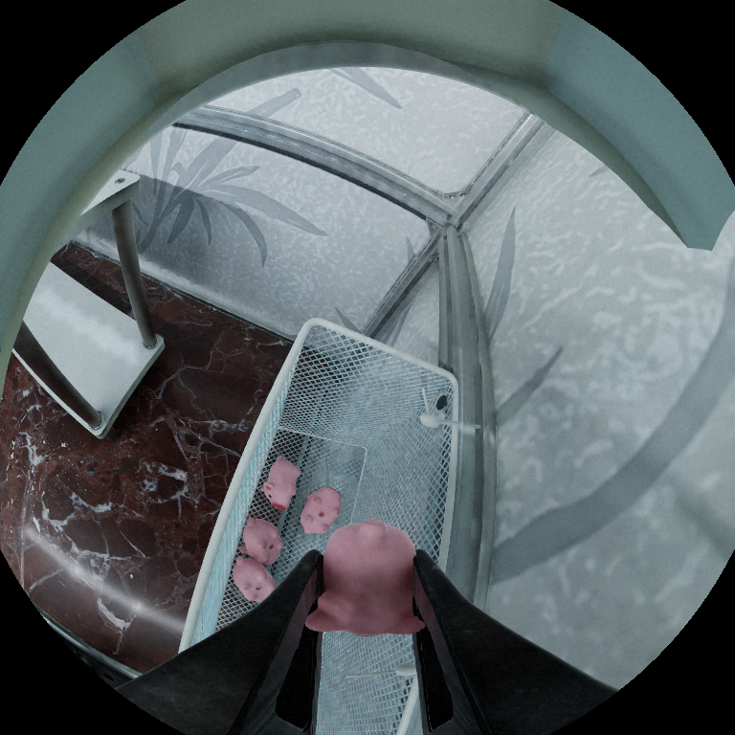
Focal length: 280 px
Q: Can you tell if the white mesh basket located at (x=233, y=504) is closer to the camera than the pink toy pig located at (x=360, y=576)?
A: No.
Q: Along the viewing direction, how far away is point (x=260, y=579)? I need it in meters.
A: 0.167
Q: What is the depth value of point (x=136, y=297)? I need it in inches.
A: 10.7
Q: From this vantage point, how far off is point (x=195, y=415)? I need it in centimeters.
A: 41.3
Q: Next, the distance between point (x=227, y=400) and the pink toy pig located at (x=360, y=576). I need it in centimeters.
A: 46.1
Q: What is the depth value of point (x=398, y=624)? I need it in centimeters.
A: 5.8
